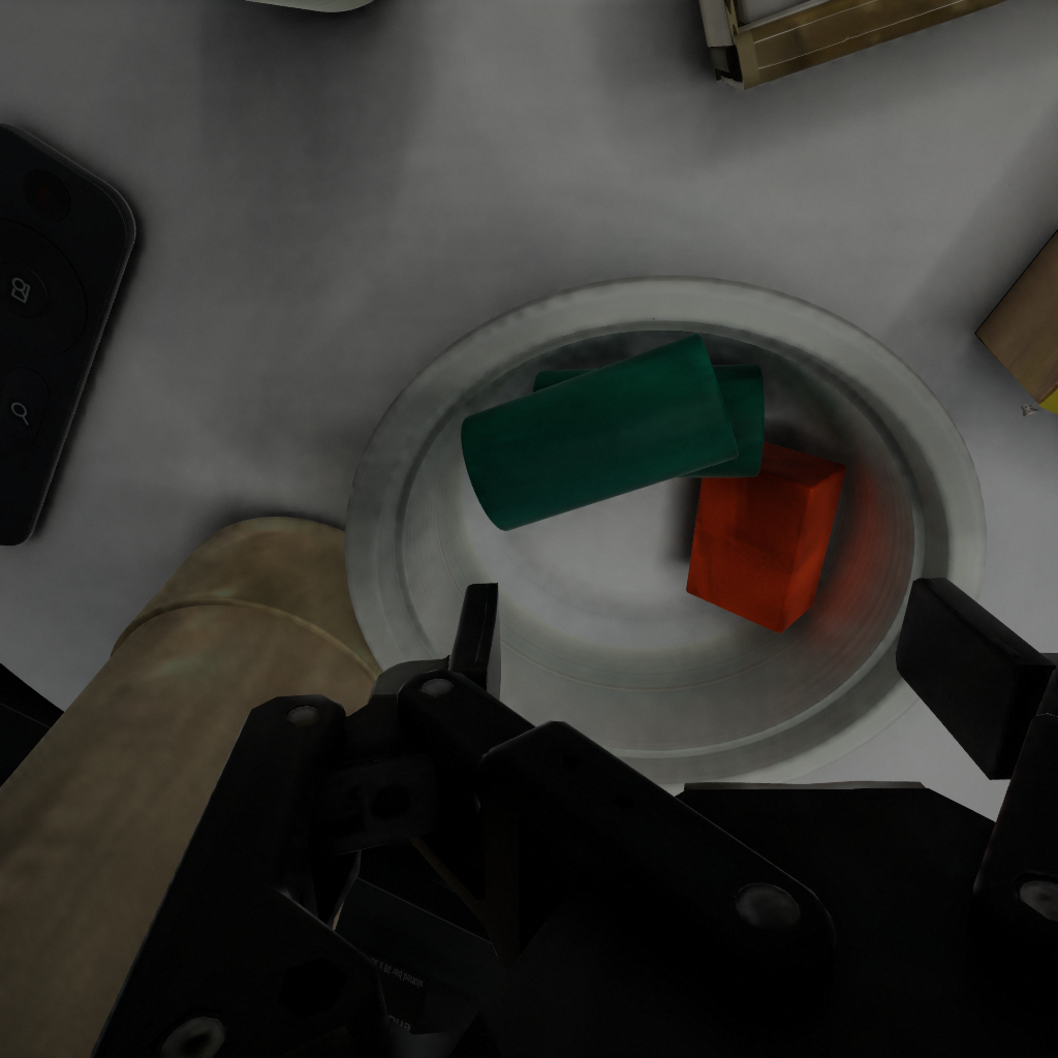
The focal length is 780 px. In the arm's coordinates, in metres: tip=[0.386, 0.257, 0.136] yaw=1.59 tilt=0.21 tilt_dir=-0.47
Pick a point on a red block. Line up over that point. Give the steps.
Red block: pixel (743, 523)
Spot straight below the gripper: (669, 445)
Offset right in the picture: about 0.021 m
Offset up in the picture: about -0.011 m
Picture right, in the arm's axes = (cos(yaw), sin(yaw)) = (cos(1.59), sin(1.59)) = (-0.019, 1.000)
Picture up, in the arm's axes = (-sin(yaw), cos(yaw)) = (-1.000, -0.019)
Move = offset right * picture right + offset up * picture up = 0.021 * (-0.019, 1.000) + (-0.011) * (-1.000, -0.019) = (0.011, 0.021) m
Target = tip + move = (0.386, 0.257) + (0.011, 0.021) = (0.397, 0.278) m
Length of the move = sqrt(0.011^2 + 0.021^2) = 0.024 m
Lined up to begin with (within 0.02 m)? 0.024 >= 0.02, so no
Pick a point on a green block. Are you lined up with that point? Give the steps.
Green block: pixel (571, 431)
Spot straight below the gripper: (669, 445)
Offset right in the picture: about -0.026 m
Offset up in the picture: about 0.031 m
Picture right, in the arm's axes = (cos(yaw), sin(yaw)) = (cos(1.59), sin(1.59)) = (-0.019, 1.000)
Picture up, in the arm's axes = (-sin(yaw), cos(yaw)) = (-1.000, -0.019)
Move = offset right * picture right + offset up * picture up = -0.026 * (-0.019, 1.000) + 0.031 * (-1.000, -0.019) = (-0.031, -0.027) m
Target = tip + move = (0.386, 0.257) + (-0.031, -0.027) = (0.355, 0.230) m
Length of the move = sqrt((-0.031)^2 + (-0.027)^2) = 0.041 m
Lined up (within 0.02 m)? 0.041 >= 0.02, so no
